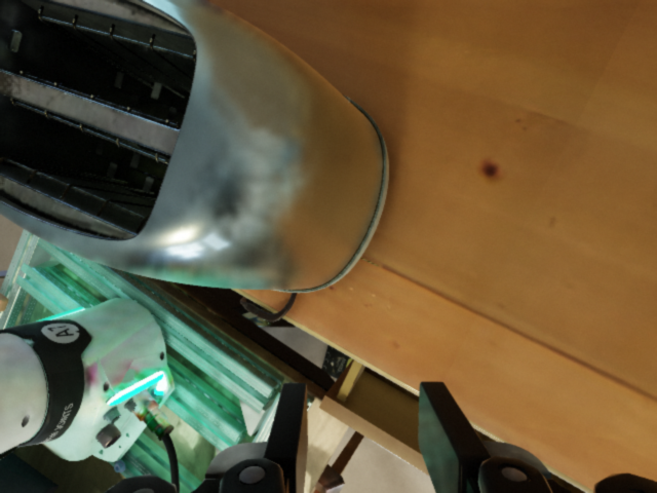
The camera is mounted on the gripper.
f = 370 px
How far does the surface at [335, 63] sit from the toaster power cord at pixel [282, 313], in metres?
~0.225 metres

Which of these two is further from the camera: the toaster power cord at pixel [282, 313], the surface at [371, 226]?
The toaster power cord at pixel [282, 313]

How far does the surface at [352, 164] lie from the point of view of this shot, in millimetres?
~211 millimetres

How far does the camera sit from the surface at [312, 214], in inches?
~7.4 inches

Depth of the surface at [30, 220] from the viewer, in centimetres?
~17.3 centimetres

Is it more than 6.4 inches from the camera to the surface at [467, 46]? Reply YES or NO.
YES

